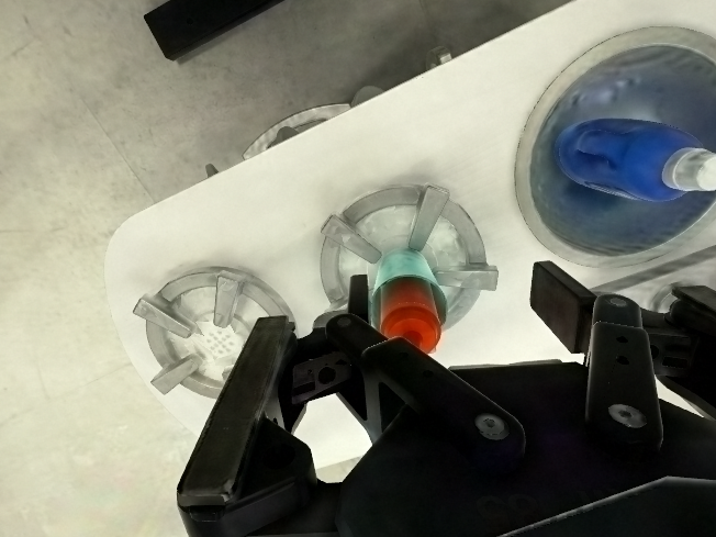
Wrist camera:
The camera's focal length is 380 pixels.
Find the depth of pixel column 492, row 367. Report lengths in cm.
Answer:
9.6 cm
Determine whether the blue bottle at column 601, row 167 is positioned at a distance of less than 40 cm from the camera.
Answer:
yep
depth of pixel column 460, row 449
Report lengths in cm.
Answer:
7.1 cm
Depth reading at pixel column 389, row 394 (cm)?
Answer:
9.9 cm
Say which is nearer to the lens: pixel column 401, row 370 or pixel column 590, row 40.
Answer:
pixel column 401, row 370
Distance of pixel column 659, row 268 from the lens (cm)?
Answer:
29.2 cm
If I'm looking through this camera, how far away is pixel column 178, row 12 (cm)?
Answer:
62.4 cm
